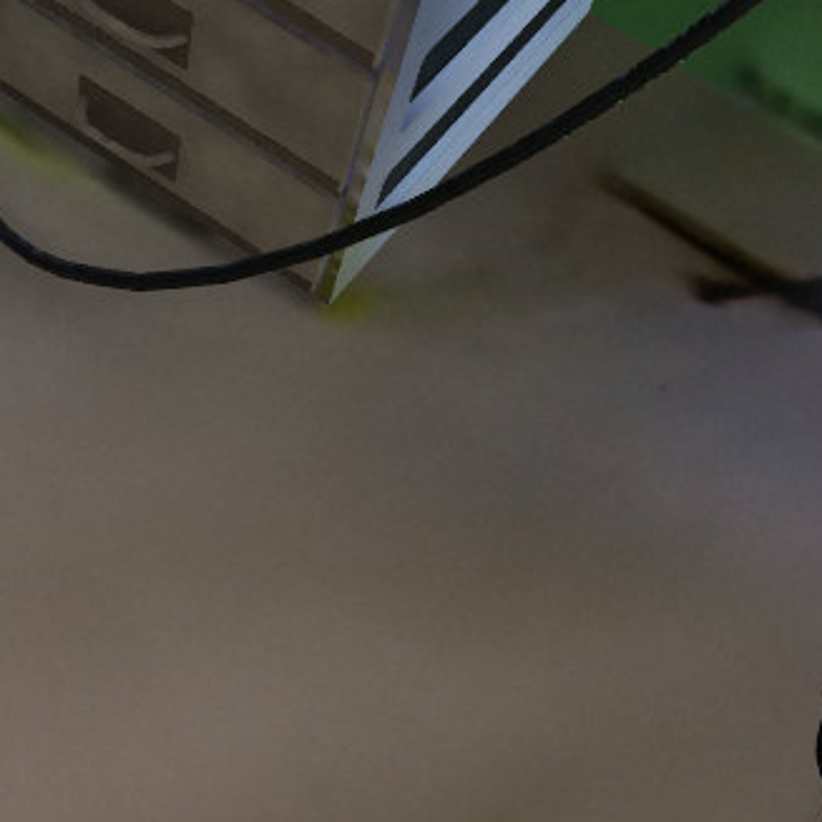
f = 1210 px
How much should the end effector move right or left, up or down, and forward or back to get to the spot at pixel (227, 13) (millimeters)?
Answer:
Left: 36 millimetres; up: 7 millimetres; forward: 276 millimetres
Tell me the end-effector-frame translation to the spot at pixel (692, 31). Report lengths in millimeters.
Answer:
Right: 81 millimetres; up: 17 millimetres; forward: 207 millimetres
lateral delta fingertips to the spot at pixel (142, 154)
Report lengths in millimeters.
Answer:
Left: 70 millimetres
how far forward must the claw go to be level with the spot at pixel (142, 154)
Report lengths in millimeters.
Answer:
311 millimetres
